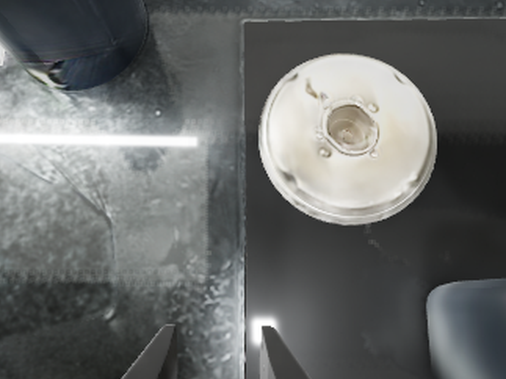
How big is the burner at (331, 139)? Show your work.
Real size ≈ 13.1 cm
Edge pixels: (258, 139), (437, 139)
Apparent size = 437 − 258 = 179 px
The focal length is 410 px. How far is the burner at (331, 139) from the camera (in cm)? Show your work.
Depth = focal length × real size ÷ apparent size = 410 × 13.1 ÷ 179 = 30.0 cm
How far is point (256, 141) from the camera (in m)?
0.319
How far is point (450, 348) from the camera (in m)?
0.241
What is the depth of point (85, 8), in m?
0.261
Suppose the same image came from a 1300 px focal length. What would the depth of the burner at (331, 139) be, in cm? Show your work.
Depth = focal length × real size ÷ apparent size = 1300 × 13.1 ÷ 179 = 95.1 cm
